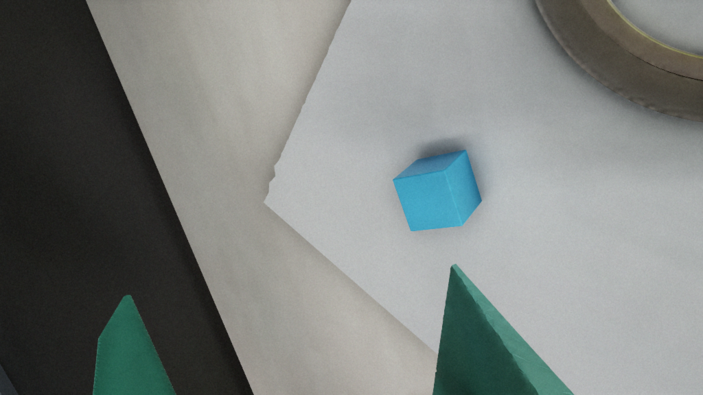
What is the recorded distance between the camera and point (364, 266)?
0.225m

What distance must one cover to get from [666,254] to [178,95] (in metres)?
0.219

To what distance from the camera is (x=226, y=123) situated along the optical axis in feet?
0.810

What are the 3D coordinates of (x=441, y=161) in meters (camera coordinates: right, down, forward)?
(0.030, -0.012, 0.173)

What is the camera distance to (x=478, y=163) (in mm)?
177

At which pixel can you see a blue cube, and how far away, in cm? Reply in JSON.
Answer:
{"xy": [447, 194], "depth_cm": 16.5}

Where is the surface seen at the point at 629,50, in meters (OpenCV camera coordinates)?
(0.073, -0.039, 0.136)

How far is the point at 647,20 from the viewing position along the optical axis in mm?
135

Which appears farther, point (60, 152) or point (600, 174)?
point (60, 152)

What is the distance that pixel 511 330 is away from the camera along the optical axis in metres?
0.078

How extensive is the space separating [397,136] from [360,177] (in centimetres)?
2.6

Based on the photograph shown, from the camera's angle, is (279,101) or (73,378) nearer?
(279,101)

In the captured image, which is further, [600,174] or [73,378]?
[73,378]

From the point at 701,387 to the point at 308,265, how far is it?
165 mm

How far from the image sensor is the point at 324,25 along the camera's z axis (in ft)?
0.647

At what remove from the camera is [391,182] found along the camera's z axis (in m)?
0.199

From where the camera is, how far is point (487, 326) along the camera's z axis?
80 millimetres

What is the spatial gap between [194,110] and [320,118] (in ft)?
0.273
